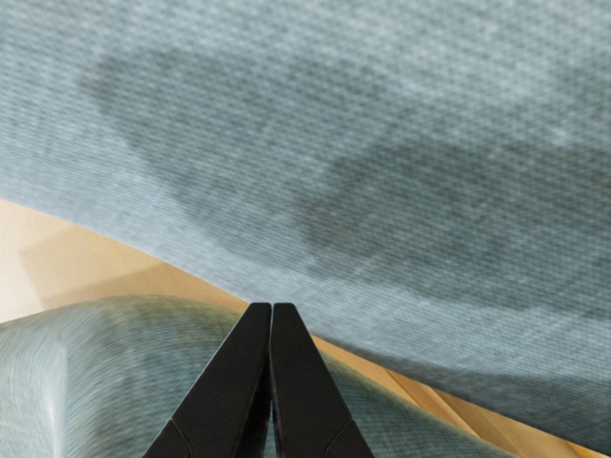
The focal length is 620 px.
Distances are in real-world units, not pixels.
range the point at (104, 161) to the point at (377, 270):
63 mm
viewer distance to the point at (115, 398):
187 mm
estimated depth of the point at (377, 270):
141 mm
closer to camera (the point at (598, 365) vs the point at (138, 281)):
The point at (598, 365)
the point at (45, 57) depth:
103 mm
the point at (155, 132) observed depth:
115 mm
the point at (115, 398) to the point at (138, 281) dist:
213 mm
